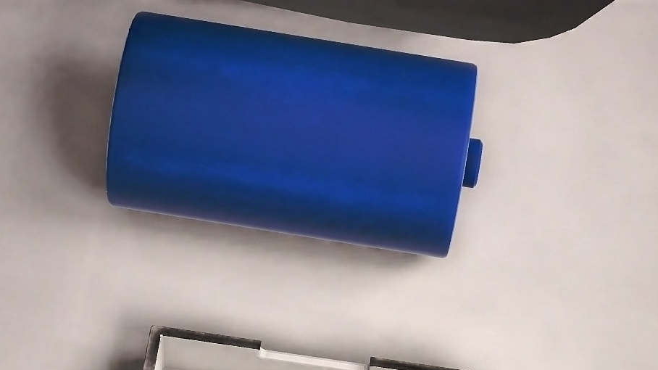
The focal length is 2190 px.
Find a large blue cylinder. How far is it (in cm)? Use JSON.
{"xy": [244, 127], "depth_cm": 35.2}
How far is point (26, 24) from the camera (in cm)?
39.3
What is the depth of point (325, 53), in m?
0.36
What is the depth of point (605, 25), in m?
0.40
